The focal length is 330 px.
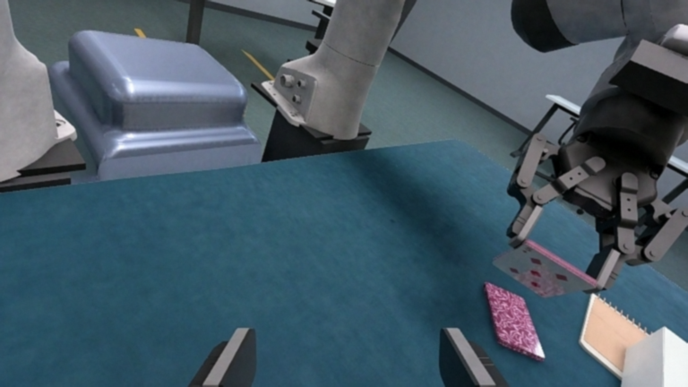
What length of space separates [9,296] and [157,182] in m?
0.160

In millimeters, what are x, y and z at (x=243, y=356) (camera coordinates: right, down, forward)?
(-38, 61, 124)

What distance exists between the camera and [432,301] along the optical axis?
37.9 cm

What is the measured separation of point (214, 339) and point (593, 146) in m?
0.363

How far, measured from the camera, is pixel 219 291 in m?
0.287

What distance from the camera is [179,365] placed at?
23.2cm

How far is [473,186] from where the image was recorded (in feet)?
2.280

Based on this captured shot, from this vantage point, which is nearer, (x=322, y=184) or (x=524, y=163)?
(x=524, y=163)

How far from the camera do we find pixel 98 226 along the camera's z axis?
293mm

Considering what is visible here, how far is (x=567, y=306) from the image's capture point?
47.6 centimetres

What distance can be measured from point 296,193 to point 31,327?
0.916 feet

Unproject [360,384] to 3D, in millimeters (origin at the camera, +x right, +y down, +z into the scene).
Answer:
(14, 156, 270)

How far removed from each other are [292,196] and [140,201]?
0.558 feet

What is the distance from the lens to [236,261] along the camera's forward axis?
1.048 ft

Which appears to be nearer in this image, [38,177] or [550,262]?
[550,262]

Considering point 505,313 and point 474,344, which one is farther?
point 505,313

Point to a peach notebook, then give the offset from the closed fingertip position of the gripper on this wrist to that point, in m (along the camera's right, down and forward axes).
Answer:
(612,339), offset (0.360, 0.130, 0.301)

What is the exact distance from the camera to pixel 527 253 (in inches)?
10.93
